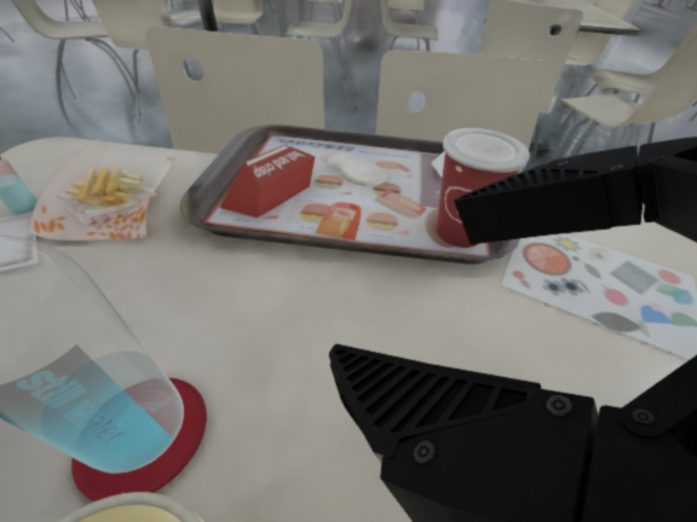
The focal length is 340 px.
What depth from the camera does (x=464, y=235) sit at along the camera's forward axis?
0.409 m

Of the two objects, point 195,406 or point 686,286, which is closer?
point 195,406

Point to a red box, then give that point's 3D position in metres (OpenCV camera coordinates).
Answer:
(271, 190), at (-0.098, -0.094, 0.463)

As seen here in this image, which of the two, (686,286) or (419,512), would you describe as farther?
(686,286)

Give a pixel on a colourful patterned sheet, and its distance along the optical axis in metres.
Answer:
[608,280], 0.391 metres

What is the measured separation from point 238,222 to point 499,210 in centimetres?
36.1

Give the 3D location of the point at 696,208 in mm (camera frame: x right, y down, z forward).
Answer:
(114, -17, 103)

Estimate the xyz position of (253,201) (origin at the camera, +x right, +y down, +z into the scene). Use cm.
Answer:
(-12.0, -7.8, 45.6)

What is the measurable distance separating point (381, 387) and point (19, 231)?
53.0cm

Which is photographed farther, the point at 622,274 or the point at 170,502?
the point at 622,274

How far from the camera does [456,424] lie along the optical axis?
0.070m

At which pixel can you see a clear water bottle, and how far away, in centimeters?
[17,301], 14.8 centimeters

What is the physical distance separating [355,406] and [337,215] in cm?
38.4

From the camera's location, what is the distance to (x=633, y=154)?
0.128 meters

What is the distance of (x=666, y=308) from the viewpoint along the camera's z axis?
36.2 cm

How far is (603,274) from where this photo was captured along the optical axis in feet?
1.306

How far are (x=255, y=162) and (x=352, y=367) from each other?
416mm

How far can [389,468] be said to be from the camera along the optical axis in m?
0.070

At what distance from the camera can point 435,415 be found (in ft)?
0.249

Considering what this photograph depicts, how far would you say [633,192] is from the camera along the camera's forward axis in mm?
124
